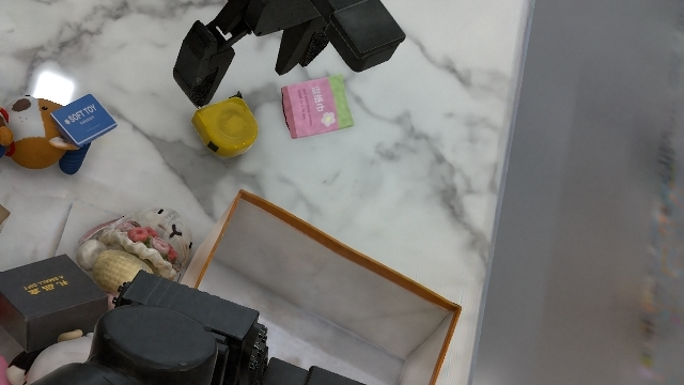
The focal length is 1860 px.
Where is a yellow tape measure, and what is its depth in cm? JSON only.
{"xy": [236, 123], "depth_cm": 167.2}
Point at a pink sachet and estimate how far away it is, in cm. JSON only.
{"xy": [310, 112], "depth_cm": 172.8}
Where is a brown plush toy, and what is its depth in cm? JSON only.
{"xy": [65, 129], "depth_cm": 155.6}
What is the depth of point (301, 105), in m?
1.727
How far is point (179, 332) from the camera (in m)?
1.136
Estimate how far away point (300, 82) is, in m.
1.742
